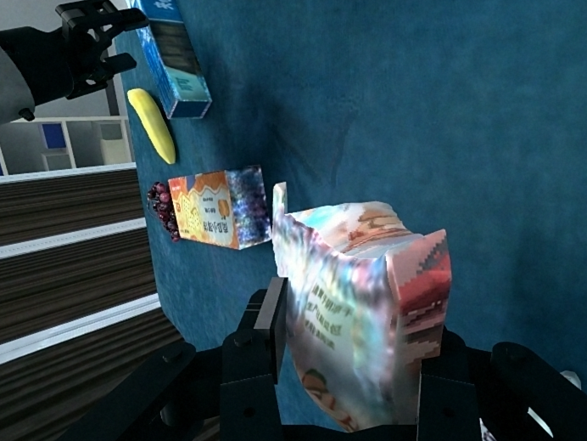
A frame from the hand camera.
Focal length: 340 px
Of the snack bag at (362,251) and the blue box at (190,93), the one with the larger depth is the blue box.
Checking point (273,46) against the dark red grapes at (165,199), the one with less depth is point (273,46).
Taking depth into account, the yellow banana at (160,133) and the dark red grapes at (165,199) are 12.4 cm apart.
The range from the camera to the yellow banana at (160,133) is 62.8 cm.
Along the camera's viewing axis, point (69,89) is 42.4 cm out.
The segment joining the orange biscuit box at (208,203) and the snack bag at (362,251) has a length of 38.7 cm.
